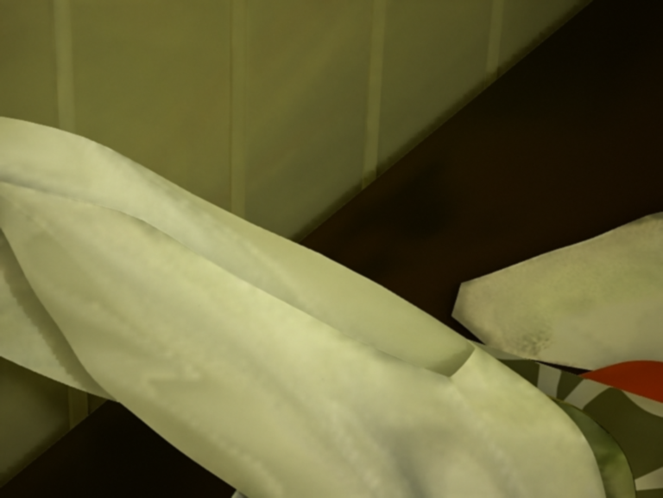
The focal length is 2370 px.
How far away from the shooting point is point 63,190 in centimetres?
54.7

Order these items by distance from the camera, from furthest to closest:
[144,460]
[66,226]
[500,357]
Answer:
[144,460], [500,357], [66,226]

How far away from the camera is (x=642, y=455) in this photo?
1.788ft

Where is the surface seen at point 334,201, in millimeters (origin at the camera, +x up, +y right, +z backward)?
(17, 1, -872)

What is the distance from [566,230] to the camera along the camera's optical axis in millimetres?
821

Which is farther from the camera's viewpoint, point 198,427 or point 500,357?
point 500,357

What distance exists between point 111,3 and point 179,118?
6.7 centimetres

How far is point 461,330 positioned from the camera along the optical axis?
77.8 centimetres

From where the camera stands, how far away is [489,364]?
0.52 m

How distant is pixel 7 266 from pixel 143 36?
178 millimetres

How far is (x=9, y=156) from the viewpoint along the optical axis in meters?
0.55

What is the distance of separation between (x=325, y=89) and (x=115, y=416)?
0.511 feet

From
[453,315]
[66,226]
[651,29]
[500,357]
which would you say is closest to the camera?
[66,226]

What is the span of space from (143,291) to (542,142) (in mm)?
378

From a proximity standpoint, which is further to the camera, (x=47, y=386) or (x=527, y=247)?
(x=527, y=247)

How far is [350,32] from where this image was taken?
0.83 meters

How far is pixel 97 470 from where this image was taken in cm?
72.2

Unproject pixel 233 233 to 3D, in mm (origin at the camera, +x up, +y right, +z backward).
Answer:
(4, -23, -549)

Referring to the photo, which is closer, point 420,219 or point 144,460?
point 144,460

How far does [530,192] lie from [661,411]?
28.6 cm

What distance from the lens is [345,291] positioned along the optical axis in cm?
54.0

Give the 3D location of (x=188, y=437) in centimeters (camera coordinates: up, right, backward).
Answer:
(-4.2, -3.1, -52.2)

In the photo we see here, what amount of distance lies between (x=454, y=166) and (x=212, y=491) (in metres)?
0.18
